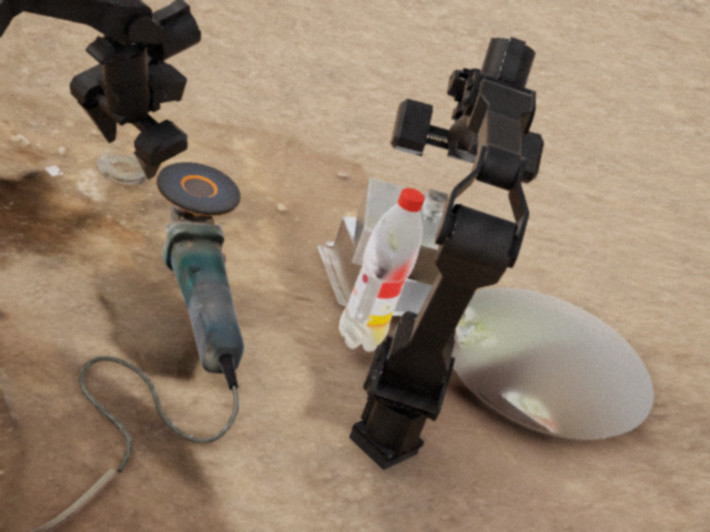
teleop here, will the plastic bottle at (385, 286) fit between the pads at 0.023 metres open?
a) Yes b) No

b

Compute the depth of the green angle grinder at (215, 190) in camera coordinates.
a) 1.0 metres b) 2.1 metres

b

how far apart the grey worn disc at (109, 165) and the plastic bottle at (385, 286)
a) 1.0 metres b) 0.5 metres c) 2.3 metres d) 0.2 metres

b

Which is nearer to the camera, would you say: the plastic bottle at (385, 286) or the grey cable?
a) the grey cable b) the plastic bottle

a

